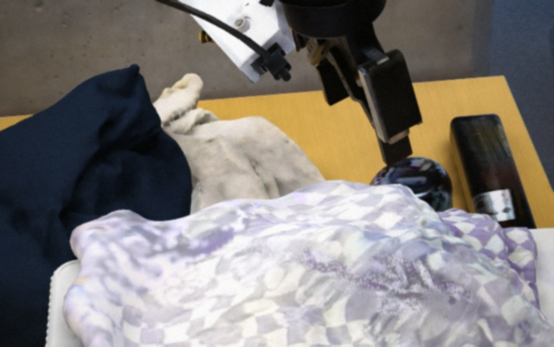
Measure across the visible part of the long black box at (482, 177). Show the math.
Real span ≈ 4.6 cm
Opposite edges: (462, 184), (515, 166)
Apparent span = √((515 - 462)² + (184 - 166)²) = 56 px
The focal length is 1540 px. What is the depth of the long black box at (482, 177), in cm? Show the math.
Distance = focal length · real span / apparent span = 1540 · 4.6 / 56 = 126.5 cm
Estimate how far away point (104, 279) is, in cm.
93.9
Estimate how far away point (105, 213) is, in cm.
112.5
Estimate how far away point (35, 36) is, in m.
1.35
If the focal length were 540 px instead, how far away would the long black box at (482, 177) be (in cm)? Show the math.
Distance = focal length · real span / apparent span = 540 · 4.6 / 56 = 44.4 cm
